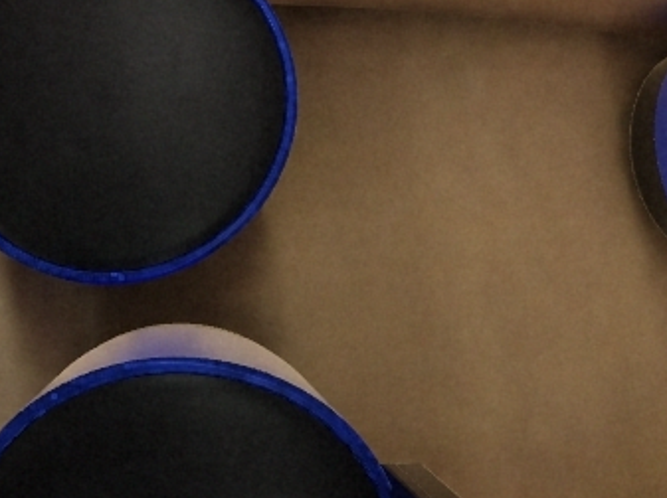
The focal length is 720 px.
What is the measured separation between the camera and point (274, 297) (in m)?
0.163

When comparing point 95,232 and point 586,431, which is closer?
point 95,232

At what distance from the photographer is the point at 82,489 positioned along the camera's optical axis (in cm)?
7.9

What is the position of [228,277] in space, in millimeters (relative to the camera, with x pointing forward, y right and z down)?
(161, -24, 7)

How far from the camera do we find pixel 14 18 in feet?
0.331

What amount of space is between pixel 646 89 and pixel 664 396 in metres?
0.083

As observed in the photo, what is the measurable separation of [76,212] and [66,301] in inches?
2.26

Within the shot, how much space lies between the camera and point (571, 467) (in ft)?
0.592

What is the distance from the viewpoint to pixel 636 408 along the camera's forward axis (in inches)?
7.28

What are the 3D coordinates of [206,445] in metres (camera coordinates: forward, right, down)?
(0.082, -0.015, 0.024)

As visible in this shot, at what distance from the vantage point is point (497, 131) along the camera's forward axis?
17.6cm

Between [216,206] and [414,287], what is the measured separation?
7.5 centimetres

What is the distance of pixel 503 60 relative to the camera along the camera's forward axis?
0.579 ft

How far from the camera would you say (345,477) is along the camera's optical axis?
0.282 ft

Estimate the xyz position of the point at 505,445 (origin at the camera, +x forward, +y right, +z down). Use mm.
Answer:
(176, 45, 49)

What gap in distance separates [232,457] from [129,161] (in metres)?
0.048

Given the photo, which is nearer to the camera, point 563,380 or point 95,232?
point 95,232

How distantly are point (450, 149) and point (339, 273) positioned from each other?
41 millimetres

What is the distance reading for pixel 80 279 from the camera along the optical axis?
0.103 metres
